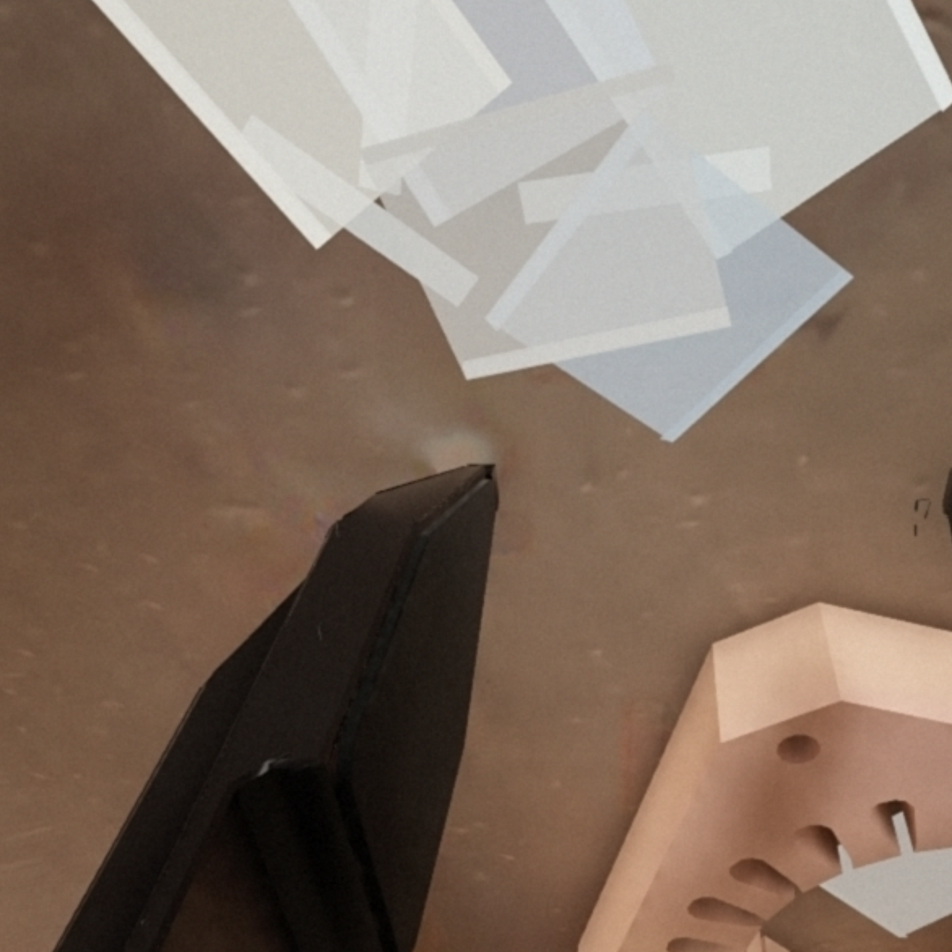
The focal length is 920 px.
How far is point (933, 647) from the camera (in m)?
0.152
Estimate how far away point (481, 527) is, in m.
0.099
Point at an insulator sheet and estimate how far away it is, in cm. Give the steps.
Position in the image: (588, 246)
Endpoints: (415, 273), (700, 194)
Size in pixels = √((700 - 415)² + (273 - 194)²) = 296 px
Real size ≈ 3.6 cm
Depth = focal length · real size / size in pixels = 920 · 3.6 / 296 = 11.2 cm
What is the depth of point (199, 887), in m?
0.052
